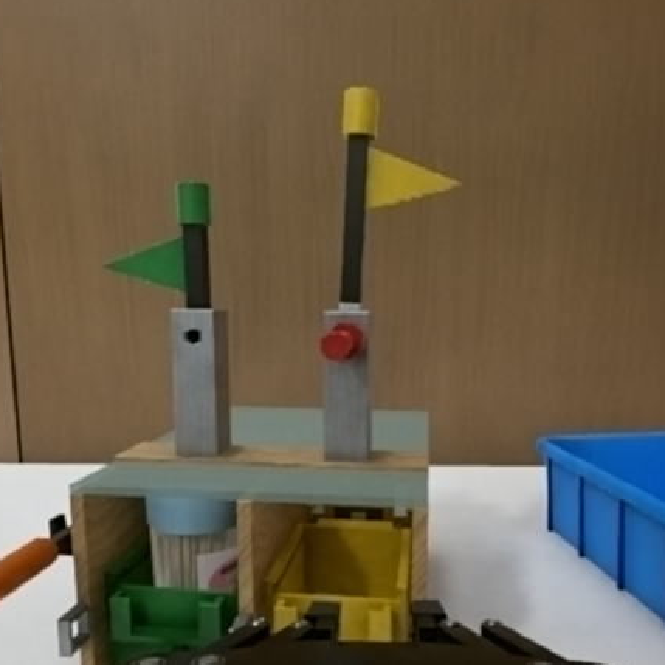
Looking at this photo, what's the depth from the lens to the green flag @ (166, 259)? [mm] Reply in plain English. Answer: Estimated at 282mm.
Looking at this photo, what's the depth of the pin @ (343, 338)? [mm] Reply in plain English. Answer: Estimated at 229mm.
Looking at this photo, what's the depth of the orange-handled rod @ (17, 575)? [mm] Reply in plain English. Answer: Estimated at 214mm.
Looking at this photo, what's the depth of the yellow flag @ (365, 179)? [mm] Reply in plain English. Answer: Estimated at 263mm.
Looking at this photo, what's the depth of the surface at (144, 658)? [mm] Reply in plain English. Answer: Estimated at 106mm.
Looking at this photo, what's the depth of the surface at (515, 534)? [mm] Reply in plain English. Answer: Estimated at 433mm.
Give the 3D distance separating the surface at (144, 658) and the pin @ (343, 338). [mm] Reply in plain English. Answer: 141mm
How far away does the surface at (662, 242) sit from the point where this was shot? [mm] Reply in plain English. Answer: About 598mm from the camera.
